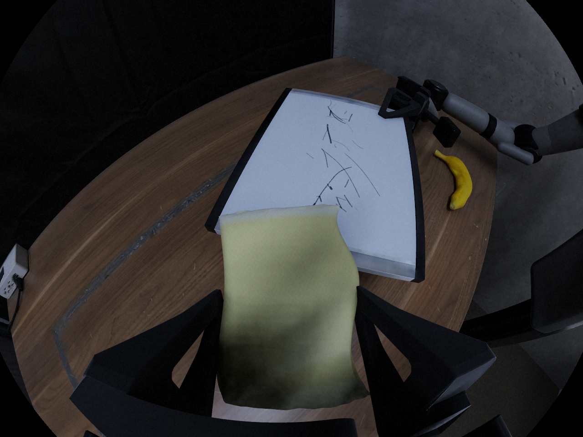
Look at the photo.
(1) What distance is the yellow toy banana at [456, 163] from the camera at?
[1] 25.1 centimetres
[2] 16.4 centimetres
[3] 38.5 centimetres
[4] 59.0 centimetres
Solution: [3] 38.5 centimetres
(2) Distance of pixel [148, 243] from the lens?
[1] 29.9 centimetres
[2] 55.4 centimetres
Solution: [1] 29.9 centimetres
(3) What distance separates pixel [497, 94] from the camera?
[1] 87.9 centimetres
[2] 44.0 centimetres
Solution: [2] 44.0 centimetres
